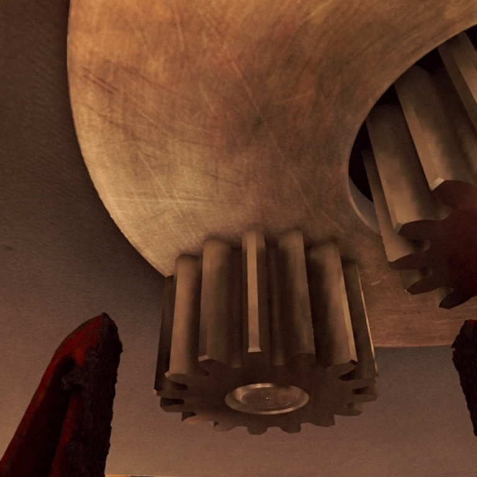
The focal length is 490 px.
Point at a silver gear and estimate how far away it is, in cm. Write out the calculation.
Location: (229, 291)
Opposite edges: (160, 331), (370, 331)
Size in pixels = 370 − 160 = 210 px
Real size ≈ 4.0 cm
Distance from the camera = focal length × real size / size in pixels = 490 × 4.0 / 210 = 9.3 cm
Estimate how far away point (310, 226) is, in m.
0.093
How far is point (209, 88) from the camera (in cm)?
6.9
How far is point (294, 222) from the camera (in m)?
0.092
